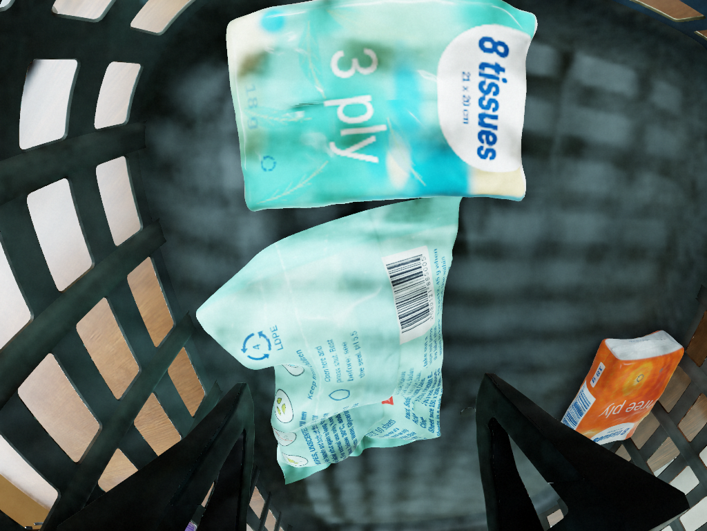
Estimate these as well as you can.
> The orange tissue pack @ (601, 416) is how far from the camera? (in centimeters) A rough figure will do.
Maybe 13cm.
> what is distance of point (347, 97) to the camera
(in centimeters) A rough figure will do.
Close to 7cm.
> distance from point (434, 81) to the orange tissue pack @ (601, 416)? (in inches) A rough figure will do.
approx 7in
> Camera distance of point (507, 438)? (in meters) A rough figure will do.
Depth: 0.10m.
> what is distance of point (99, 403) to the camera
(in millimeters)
67mm or so.
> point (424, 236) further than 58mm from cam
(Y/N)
Y
